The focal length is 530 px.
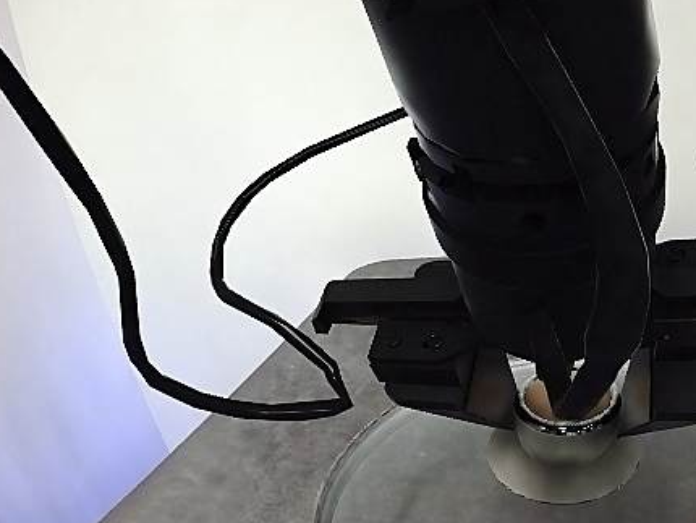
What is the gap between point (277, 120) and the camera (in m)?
0.780

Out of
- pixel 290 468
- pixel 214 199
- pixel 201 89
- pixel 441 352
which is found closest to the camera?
pixel 441 352

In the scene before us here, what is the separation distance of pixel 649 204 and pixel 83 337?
120.1 cm

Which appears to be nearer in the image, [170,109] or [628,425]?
[628,425]

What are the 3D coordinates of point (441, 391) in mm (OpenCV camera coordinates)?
(30, 41, 164)

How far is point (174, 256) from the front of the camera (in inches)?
38.86

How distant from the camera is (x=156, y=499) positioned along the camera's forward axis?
1.283 ft

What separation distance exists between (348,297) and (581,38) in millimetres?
124

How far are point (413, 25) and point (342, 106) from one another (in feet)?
2.222

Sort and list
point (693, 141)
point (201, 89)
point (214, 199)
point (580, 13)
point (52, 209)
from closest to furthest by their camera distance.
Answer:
point (580, 13), point (693, 141), point (201, 89), point (214, 199), point (52, 209)

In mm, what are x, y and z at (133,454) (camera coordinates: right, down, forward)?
(-528, 493, 1190)

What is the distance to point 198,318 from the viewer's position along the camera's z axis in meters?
1.030

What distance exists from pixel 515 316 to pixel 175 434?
4.263 ft

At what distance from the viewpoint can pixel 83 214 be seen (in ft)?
3.455

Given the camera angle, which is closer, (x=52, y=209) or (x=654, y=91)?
(x=654, y=91)

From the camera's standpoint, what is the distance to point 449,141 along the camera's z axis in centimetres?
9.6

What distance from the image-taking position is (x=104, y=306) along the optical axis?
1145 mm

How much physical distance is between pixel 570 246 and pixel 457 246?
0.085 ft

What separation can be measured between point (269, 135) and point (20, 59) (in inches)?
25.72

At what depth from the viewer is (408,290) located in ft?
0.566

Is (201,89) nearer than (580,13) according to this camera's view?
No

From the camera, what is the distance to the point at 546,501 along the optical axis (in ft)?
0.592

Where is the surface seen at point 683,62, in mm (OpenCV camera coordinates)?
(421, -234, 528)
